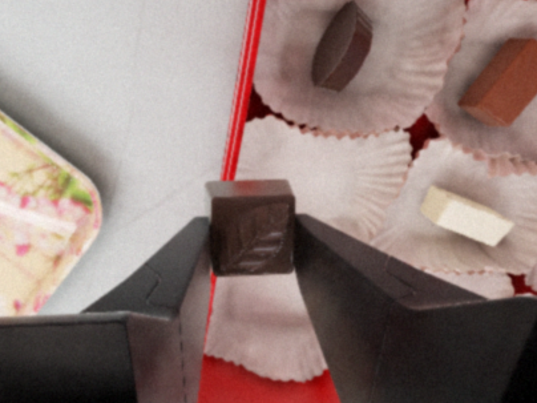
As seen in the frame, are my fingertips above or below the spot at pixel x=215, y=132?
below
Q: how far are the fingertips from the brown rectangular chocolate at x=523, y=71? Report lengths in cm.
14.8 centimeters
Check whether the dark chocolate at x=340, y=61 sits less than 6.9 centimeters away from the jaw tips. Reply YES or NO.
NO
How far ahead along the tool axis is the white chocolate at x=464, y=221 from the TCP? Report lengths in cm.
5.6 centimeters
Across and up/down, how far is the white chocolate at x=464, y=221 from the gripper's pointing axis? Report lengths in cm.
11.2 centimeters right; 2.9 centimeters down
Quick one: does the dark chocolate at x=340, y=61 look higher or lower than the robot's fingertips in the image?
higher
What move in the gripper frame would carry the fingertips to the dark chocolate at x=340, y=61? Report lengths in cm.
4.6 centimeters right; 4.2 centimeters up; 6.6 centimeters forward
